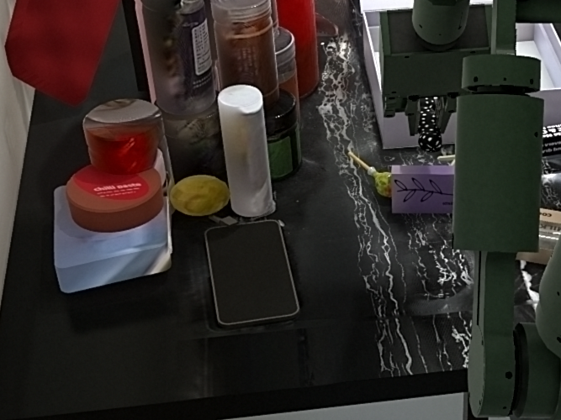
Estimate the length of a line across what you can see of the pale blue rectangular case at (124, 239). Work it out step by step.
Physical span ≈ 11.4 cm
Edge pixels: (53, 239), (171, 239)
Apparent span = 171 - 53 = 118 px
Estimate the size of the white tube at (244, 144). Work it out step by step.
Physical span ≈ 14.0 cm
Edge pixels: (238, 85), (252, 216)
Apparent span = sqrt((252 - 238)^2 + (216 - 85)^2) = 132 px
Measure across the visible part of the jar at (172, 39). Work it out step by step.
Physical span ≈ 6.2 cm
Edge pixels: (147, 44), (208, 34)
Apparent span = sqrt((208 - 147)^2 + (44 - 34)^2) = 62 px
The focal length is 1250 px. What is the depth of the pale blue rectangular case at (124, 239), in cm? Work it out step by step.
Depth = focal length * physical span / apparent span = 1250 * 11.4 / 118 = 120.8 cm
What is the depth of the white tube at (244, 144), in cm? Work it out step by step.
Depth = focal length * physical span / apparent span = 1250 * 14.0 / 132 = 132.6 cm
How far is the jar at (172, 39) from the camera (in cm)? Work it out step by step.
Depth = focal length * physical span / apparent span = 1250 * 6.2 / 62 = 125.0 cm
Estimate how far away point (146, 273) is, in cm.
121.7
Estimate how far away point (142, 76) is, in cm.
149.4
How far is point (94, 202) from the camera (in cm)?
121.8
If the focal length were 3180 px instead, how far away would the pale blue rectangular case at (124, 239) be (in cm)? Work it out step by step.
Depth = focal length * physical span / apparent span = 3180 * 11.4 / 118 = 307.2 cm
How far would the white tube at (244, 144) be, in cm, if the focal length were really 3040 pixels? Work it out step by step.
Depth = focal length * physical span / apparent span = 3040 * 14.0 / 132 = 322.4 cm
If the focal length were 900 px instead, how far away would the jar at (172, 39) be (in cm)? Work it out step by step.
Depth = focal length * physical span / apparent span = 900 * 6.2 / 62 = 90.0 cm
